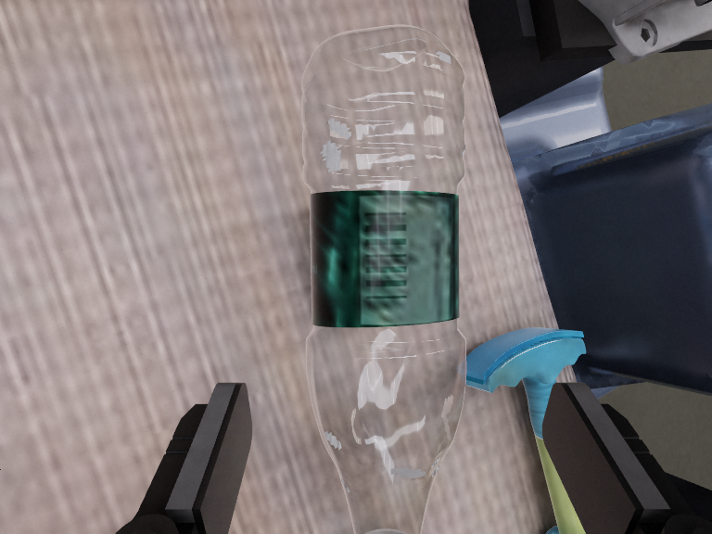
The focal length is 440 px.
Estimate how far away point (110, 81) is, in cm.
17.9
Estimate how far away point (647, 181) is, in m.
0.331
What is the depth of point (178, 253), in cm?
18.7
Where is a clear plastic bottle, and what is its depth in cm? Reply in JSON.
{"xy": [394, 82], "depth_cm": 14.7}
